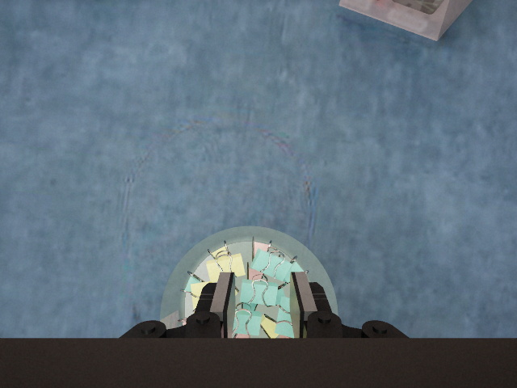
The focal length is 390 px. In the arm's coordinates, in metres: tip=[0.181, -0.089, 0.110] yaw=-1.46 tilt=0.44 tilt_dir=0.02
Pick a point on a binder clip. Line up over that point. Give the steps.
Binder clip: pixel (264, 293)
Going straight down, the gripper lands at: (258, 290)
Gap right in the image ≈ 0.004 m
Gap up in the image ≈ -0.002 m
Image right, in the arm's axes = (cos(yaw), sin(yaw)) = (cos(-1.46), sin(-1.46)) = (0.111, -0.994)
Image up, in the arm's axes = (-sin(yaw), cos(yaw)) = (0.994, 0.111)
Move = gap right · image right + gap up · image up = 0.004 · (0.111, -0.994) + (-0.002) · (0.994, 0.111) = (-0.002, -0.004) m
New position = tip + move = (0.181, -0.089) + (-0.002, -0.004) = (0.179, -0.093) m
Distance to move = √((-0.002)² + (-0.004)²) = 0.004 m
Lined up already (within 0.02 m)? 0.004 < 0.02, so yes
